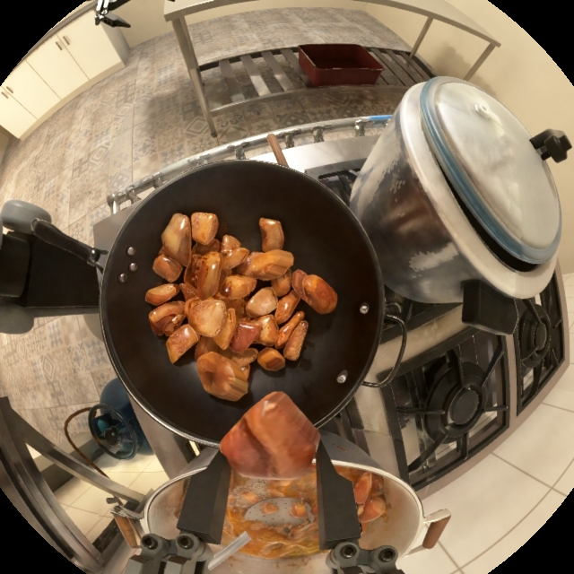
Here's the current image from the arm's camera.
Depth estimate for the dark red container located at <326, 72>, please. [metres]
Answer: around 0.965 metres
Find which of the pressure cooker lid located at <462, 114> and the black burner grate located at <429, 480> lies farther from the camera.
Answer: the black burner grate
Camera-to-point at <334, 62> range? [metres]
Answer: around 1.115 metres
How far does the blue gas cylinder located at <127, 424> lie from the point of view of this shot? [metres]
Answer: around 0.568 metres
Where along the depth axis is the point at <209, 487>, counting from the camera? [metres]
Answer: around 0.068 metres
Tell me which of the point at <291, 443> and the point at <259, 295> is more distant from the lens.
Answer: the point at <259, 295>
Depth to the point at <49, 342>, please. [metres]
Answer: around 1.047 metres
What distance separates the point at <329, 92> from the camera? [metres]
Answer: around 1.119 metres
